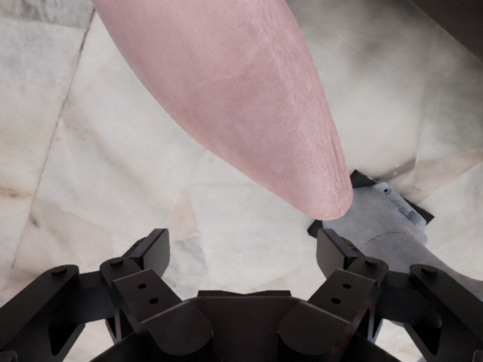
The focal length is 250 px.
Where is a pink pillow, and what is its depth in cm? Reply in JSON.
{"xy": [265, 58], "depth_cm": 16.7}
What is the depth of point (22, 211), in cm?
56.7
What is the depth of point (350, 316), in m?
0.063
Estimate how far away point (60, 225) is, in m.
0.580
